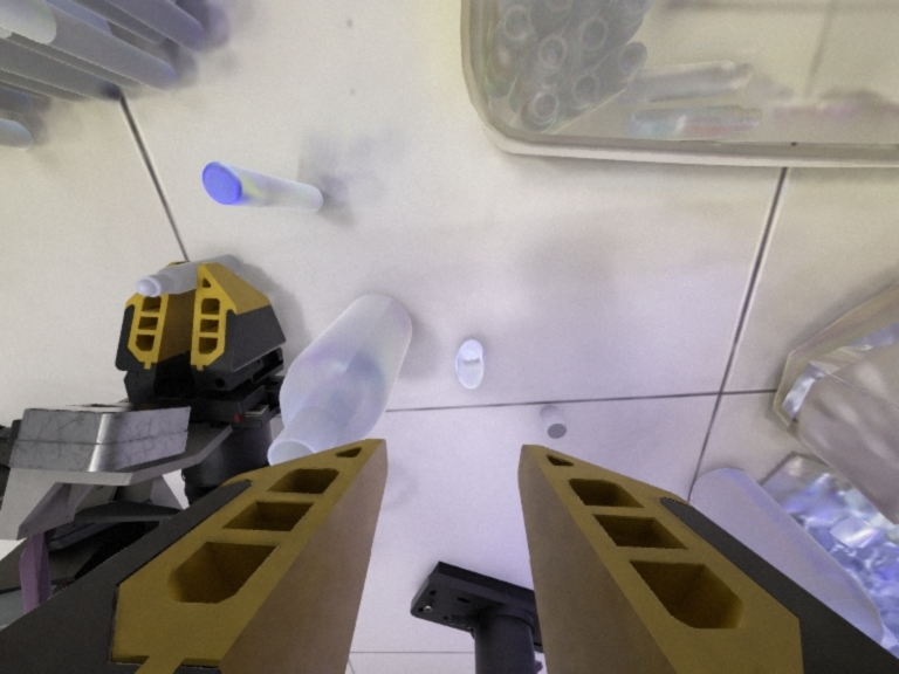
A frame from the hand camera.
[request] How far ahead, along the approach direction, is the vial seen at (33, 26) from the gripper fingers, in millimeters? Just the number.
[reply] 90
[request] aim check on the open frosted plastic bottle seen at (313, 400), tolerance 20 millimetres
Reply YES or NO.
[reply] NO
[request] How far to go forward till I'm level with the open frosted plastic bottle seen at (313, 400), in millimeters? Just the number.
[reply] 37
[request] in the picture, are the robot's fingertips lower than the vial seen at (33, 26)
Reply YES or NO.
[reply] YES
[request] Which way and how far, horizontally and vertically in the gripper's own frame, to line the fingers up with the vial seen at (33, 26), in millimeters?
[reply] left 171; up 133
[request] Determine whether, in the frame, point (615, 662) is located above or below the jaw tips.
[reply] below
